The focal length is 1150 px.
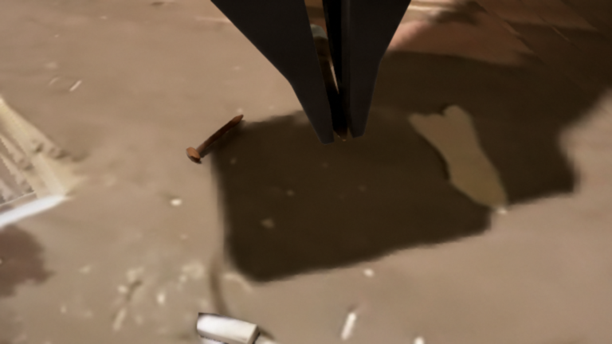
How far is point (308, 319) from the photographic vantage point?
0.319m

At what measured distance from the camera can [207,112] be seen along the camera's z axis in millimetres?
400

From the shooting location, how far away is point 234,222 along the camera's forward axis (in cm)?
35.5

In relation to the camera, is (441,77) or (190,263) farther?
(441,77)

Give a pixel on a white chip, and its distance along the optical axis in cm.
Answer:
[226,328], 31.6 cm

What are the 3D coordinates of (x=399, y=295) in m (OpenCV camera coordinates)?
(0.026, 0.035, 0.320)

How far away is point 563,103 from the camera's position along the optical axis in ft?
1.221

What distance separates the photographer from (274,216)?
0.354 metres

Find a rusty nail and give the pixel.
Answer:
(193, 157)

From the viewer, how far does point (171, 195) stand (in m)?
0.369

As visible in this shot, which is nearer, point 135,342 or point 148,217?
point 135,342

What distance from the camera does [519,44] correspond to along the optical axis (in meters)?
0.400

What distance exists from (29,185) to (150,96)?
0.056 metres

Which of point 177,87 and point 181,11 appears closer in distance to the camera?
point 177,87

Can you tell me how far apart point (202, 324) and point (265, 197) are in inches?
2.23

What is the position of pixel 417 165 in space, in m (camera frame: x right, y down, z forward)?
(0.035, -0.002, 0.361)

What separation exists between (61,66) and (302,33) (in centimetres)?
20.3

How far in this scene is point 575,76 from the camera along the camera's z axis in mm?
382

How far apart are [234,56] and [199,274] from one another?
0.366 feet
